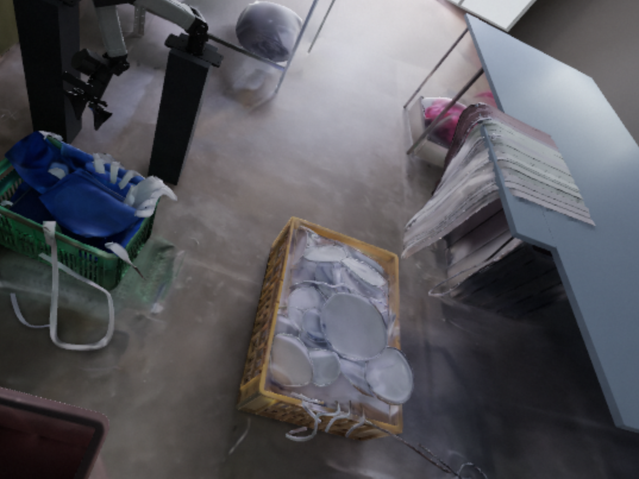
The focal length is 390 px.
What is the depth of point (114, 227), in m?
1.352
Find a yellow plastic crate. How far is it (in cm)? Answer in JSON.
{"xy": [268, 303], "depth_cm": 152.5}
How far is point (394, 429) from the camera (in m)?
1.295
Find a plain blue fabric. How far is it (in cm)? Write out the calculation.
Location: (93, 202)
Edges: (67, 229), (108, 189)
Span in pixels = sqrt((108 - 67)^2 + (229 - 189)^2) = 57 px
Physical span ≈ 20.5 cm
Depth = focal length * physical span / span in pixels = 390 * 20.5 / 57 = 140.3 cm
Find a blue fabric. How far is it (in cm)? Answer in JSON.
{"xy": [106, 178], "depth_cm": 146.4}
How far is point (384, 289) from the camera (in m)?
1.672
